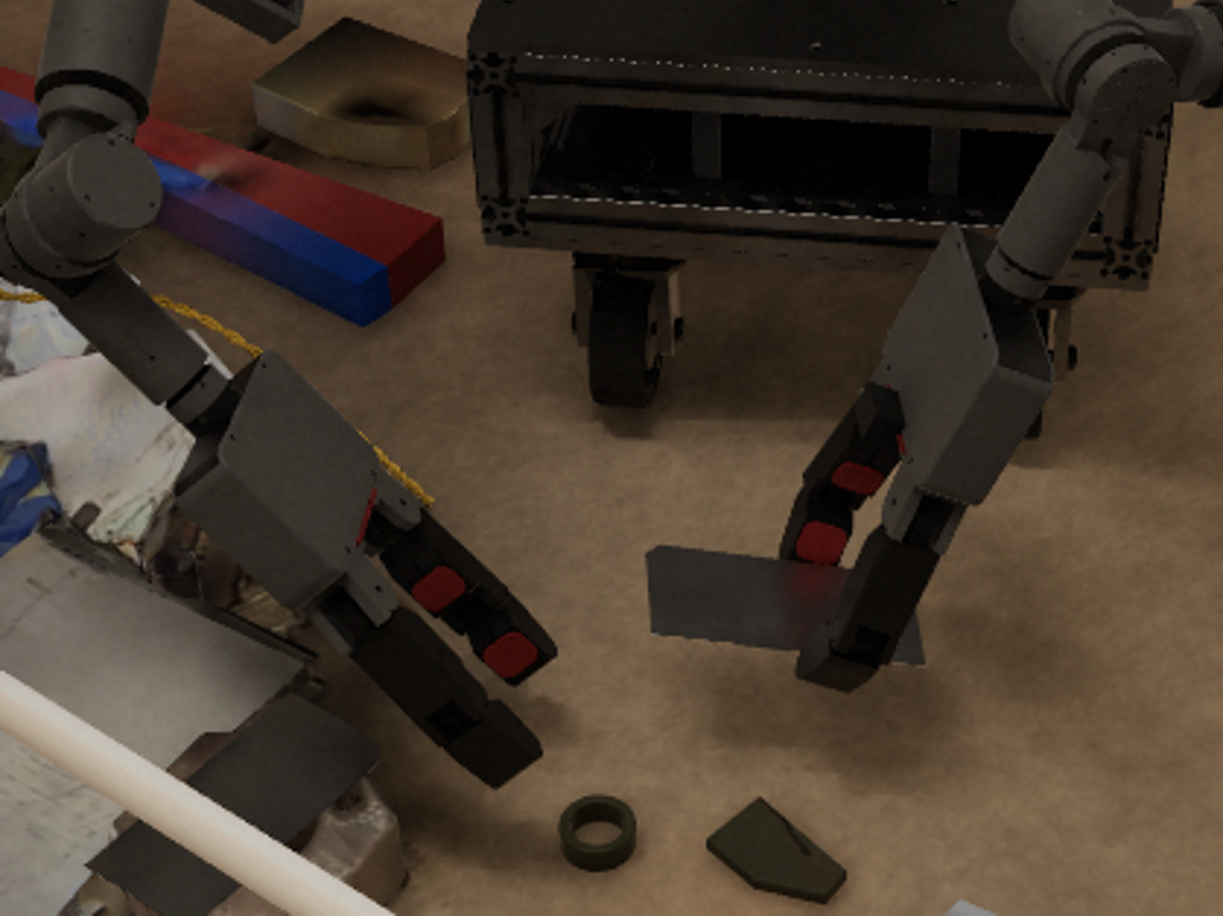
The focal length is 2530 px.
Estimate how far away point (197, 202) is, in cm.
230.9
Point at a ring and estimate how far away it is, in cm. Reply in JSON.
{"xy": [608, 859], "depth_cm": 175.3}
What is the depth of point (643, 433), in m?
2.133
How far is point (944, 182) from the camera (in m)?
1.979
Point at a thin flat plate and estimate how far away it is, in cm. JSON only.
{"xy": [687, 599], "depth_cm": 176.6}
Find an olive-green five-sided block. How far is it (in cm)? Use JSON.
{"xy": [760, 850], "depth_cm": 176.0}
